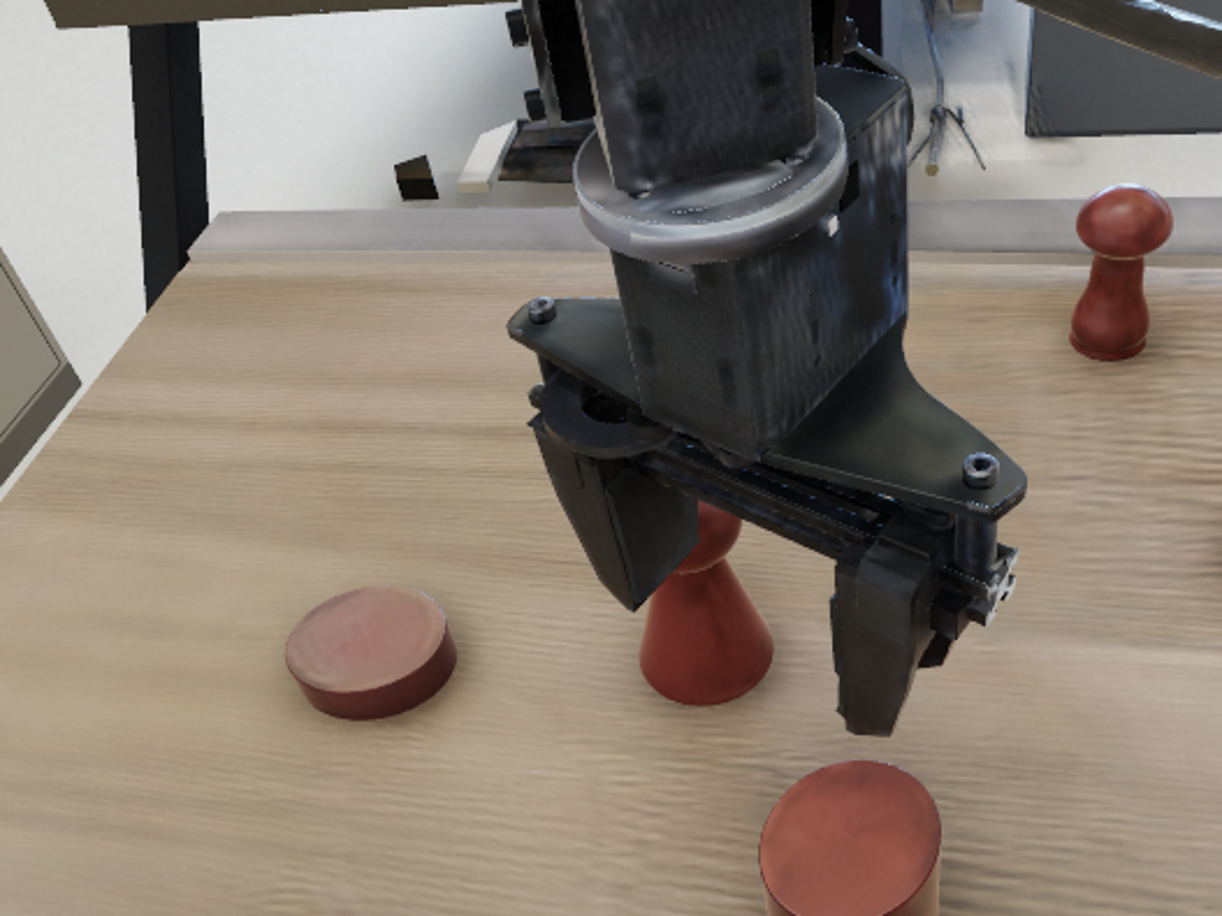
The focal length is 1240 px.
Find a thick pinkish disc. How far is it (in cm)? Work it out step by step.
Position in the image: (362, 671)
Opposite edges: (299, 689), (444, 617)
Size in pixels = √((444 - 299)² + (689 - 617)²) = 162 px
Actual size ≈ 4.6 cm
Distance = focal length · actual size / size in pixels = 1240 · 4.6 / 162 = 35.2 cm
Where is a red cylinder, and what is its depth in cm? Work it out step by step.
Position in the image: (835, 852)
Opposite edges: (762, 884), (938, 884)
Size in pixels = 938 - 762 = 176 px
Actual size ≈ 3.7 cm
Distance = focal length · actual size / size in pixels = 1240 · 3.7 / 176 = 26.1 cm
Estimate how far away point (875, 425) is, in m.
0.201
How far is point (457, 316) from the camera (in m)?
0.491
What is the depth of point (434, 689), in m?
0.357
